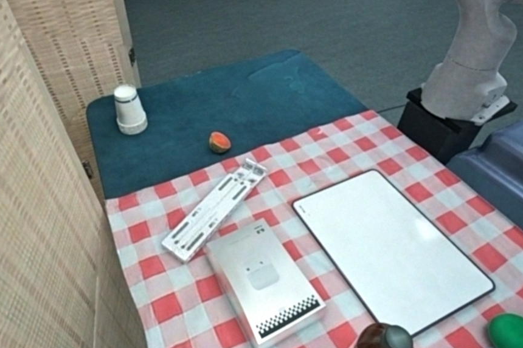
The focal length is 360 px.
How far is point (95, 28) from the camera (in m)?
0.968
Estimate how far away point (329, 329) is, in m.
0.570
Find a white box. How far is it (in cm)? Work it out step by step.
Position in the image: (258, 295)
Opposite edges: (229, 300), (296, 264)
Span in the image = sqrt((296 - 229)^2 + (300 - 264)^2) = 76 px
Actual span ≈ 12.7 cm
Depth = focal length * actual span / span in the image = 360 * 12.7 / 76 = 60.2 cm
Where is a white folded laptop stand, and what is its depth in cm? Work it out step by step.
Position in the image: (215, 203)
Opposite edges: (204, 198), (226, 218)
Span in the image = sqrt((226 - 204)^2 + (218 - 198)^2) = 30 px
Actual span ≈ 6.3 cm
Depth = focal length * actual span / span in the image = 360 * 6.3 / 30 = 75.6 cm
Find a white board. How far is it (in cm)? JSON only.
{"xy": [370, 237], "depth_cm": 68.2}
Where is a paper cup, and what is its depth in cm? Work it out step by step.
Position in the image: (129, 108)
Opposite edges: (127, 84), (132, 126)
Span in the image = sqrt((132 - 127)^2 + (126 - 84)^2) = 42 px
Actual span ≈ 10.7 cm
Depth = focal length * actual span / span in the image = 360 * 10.7 / 42 = 91.7 cm
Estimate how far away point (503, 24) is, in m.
0.757
